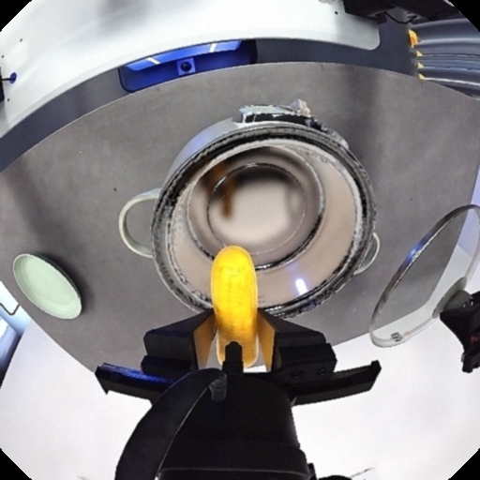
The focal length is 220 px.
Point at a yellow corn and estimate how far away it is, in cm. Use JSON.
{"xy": [242, 283], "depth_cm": 13.0}
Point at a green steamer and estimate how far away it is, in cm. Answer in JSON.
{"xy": [231, 177], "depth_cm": 25.1}
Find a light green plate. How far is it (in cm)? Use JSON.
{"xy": [66, 303], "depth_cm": 39.4}
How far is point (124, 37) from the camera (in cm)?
16.4
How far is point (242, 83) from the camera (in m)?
0.231
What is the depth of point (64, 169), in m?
0.249
